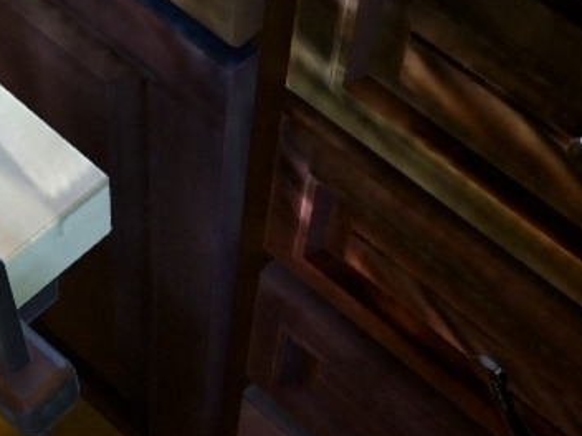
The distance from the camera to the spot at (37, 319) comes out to 1084 mm.
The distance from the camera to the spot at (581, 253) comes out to 511 mm.
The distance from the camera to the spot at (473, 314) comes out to 601 mm.
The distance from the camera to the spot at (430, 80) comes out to 505 mm.
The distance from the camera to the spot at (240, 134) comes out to 657 mm.
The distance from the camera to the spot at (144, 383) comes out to 999 mm.
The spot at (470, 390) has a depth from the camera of 636 mm.
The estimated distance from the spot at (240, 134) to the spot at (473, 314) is 145 mm.
